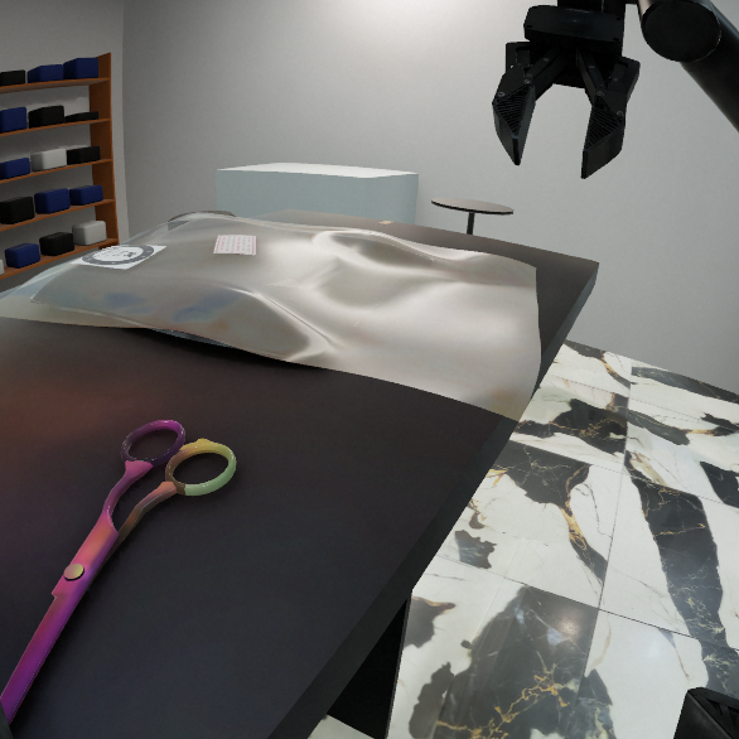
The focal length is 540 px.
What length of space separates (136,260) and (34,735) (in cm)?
30.4

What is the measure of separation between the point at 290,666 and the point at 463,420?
130mm

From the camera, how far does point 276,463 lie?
183 mm

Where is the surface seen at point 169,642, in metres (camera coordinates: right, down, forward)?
(-0.050, 0.065, 0.113)

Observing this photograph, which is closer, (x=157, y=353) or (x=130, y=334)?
(x=157, y=353)

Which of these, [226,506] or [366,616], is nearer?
[366,616]

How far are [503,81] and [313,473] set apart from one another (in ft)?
1.075

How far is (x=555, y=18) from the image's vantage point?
35.6 cm

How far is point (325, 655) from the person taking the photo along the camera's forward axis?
0.114 m

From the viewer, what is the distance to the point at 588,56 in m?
0.349

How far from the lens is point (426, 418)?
0.217m

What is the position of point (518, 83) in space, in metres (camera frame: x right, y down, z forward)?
(0.107, -0.213, 0.349)

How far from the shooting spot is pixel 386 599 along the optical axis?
0.461 feet

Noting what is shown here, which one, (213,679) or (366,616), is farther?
(366,616)

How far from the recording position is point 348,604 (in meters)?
0.129

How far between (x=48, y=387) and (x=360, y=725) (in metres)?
1.182

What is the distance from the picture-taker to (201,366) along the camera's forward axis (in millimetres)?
251
